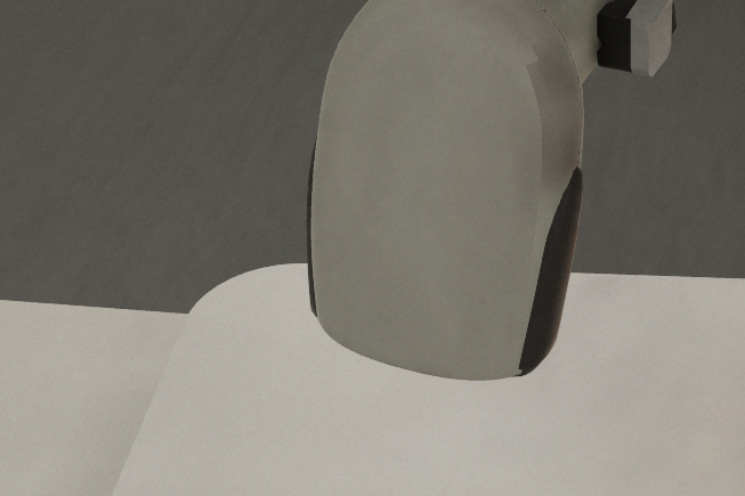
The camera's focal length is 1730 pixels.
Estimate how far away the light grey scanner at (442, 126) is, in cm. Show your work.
True size ≈ 6.5 cm
Opposite edges: (322, 94), (580, 164)
Apparent size = sqrt((580 - 322)^2 + (164 - 94)^2) = 267 px
Depth = focal length * true size / apparent size = 1730 * 6.5 / 267 = 42.1 cm
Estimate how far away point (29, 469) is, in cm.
67.7
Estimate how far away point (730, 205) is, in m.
2.072
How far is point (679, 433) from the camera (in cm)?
60.4
